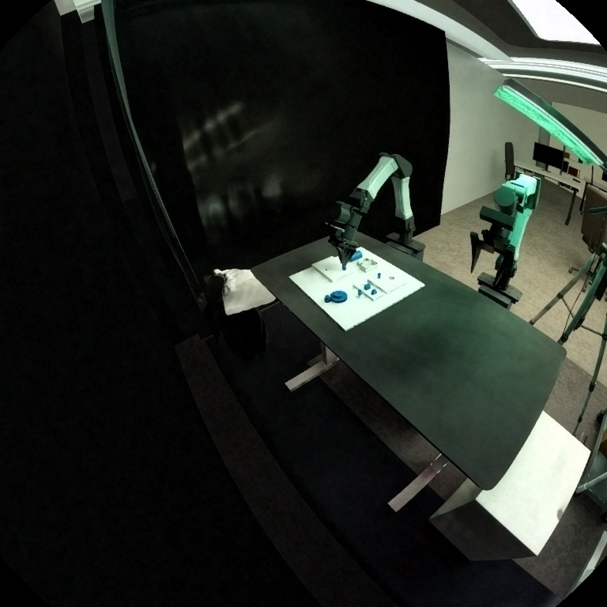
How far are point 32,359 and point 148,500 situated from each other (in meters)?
0.323

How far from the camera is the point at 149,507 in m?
0.338

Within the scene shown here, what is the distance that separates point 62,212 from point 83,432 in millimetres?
646

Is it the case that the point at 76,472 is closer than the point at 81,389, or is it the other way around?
the point at 76,472

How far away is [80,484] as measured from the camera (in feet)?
0.699

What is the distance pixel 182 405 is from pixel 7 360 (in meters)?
1.072

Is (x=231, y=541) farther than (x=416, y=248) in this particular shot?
No

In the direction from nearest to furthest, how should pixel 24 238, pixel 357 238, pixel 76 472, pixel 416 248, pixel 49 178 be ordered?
pixel 76 472
pixel 24 238
pixel 49 178
pixel 416 248
pixel 357 238

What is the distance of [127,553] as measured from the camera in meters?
0.195

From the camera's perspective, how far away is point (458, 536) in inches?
26.86

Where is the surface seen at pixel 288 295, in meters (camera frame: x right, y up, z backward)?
(-0.055, 0.031, -1.020)

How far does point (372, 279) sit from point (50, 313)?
988 mm

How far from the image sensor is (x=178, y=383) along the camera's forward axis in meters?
1.353

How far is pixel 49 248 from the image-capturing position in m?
0.417

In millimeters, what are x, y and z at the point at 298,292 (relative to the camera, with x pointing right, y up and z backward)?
(-19, 43, -1027)

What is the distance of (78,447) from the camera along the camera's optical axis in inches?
10.24

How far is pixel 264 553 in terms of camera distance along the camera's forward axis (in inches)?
27.33
